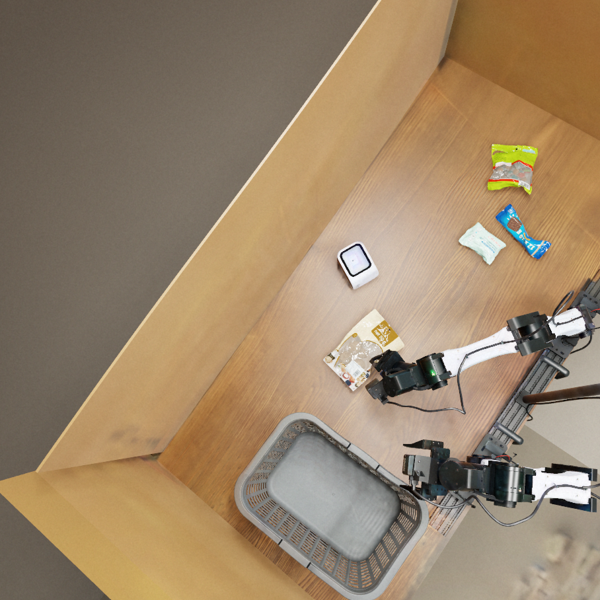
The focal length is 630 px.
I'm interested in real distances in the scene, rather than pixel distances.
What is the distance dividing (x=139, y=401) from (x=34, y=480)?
0.275 metres

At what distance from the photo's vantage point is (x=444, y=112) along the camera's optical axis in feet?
6.677

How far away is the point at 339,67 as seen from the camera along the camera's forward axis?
124.5cm

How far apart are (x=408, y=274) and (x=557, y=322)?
0.490 m

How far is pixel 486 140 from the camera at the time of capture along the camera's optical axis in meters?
2.003

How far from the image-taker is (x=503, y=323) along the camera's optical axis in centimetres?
188.1

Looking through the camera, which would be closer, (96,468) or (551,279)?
(96,468)

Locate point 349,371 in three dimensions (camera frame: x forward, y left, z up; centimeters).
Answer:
(186.5, -14.5, -21.1)

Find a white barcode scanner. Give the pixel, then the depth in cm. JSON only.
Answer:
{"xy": [349, 262], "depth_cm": 191.8}

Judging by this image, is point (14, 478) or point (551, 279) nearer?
point (14, 478)

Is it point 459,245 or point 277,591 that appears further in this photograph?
point 459,245

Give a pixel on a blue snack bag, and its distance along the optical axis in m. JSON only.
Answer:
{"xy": [511, 220], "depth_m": 1.910}

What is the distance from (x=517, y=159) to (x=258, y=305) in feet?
2.973

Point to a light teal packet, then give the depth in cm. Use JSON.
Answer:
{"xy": [472, 239], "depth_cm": 191.7}

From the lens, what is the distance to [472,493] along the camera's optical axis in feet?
5.750

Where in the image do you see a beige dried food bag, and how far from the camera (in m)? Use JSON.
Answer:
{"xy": [363, 344], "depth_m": 1.872}

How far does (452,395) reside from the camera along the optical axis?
185.0cm

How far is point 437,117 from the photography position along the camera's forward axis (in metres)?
2.034

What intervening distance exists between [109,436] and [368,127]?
1035mm

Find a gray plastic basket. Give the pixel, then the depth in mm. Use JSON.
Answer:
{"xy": [329, 473], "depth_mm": 1809}

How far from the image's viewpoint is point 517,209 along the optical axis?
194.9cm

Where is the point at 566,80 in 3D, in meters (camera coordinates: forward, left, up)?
(1.826, -0.764, 0.630)
